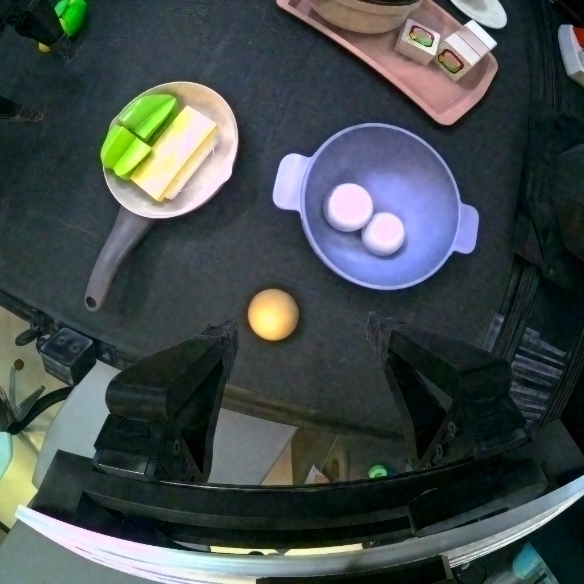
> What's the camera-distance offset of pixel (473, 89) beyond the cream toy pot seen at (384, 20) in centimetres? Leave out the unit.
3.4
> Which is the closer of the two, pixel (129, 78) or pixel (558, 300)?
pixel (129, 78)
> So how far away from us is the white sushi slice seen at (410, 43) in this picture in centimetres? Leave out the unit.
19.4
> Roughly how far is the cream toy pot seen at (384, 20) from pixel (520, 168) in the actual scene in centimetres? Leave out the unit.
20.9
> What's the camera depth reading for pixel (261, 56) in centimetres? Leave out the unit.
21.6
